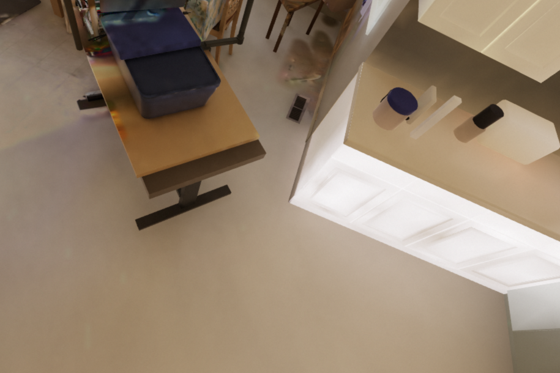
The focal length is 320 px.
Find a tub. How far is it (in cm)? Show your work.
Position in the image: (169, 85)
Edge pixels: (124, 79), (208, 59)
Size in the image = √((208 − 124)² + (79 − 59)²) = 86 px
Real size ≈ 40.0 cm
Distance from the camera = focal length × real size ÷ size in the image = 320 × 40.0 ÷ 86 = 148.8 cm
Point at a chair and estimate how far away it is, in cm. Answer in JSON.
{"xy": [223, 24], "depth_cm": 234.5}
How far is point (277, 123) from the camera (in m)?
2.693
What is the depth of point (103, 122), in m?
2.222
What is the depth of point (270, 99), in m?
2.806
